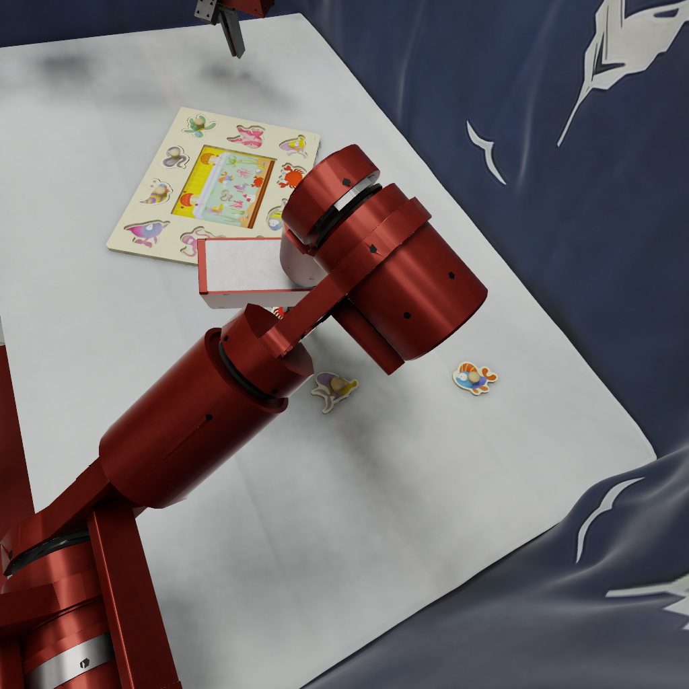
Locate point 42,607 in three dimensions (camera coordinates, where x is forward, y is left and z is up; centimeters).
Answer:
(23.2, 15.2, -13.3)

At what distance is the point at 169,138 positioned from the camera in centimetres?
67.8

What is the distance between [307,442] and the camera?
18.66 inches

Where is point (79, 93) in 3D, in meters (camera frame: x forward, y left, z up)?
(0.718, 0.414, 0.392)

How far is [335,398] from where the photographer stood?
1.637 ft

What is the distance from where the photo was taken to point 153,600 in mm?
254

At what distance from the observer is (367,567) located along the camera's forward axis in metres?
0.42

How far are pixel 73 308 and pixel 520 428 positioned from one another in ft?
1.71

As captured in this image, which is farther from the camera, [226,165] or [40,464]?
[226,165]

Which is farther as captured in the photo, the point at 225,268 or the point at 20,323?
the point at 20,323

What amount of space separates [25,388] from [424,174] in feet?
1.98

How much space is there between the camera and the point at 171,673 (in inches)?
9.22

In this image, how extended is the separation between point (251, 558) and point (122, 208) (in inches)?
18.43

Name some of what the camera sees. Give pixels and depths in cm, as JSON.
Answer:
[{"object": "wooden ocean puzzle board", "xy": [221, 165], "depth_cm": 66.9}]

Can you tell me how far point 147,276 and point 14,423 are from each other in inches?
23.64

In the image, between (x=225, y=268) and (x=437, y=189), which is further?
(x=437, y=189)

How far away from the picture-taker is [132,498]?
243 mm

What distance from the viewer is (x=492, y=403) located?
52.5 cm
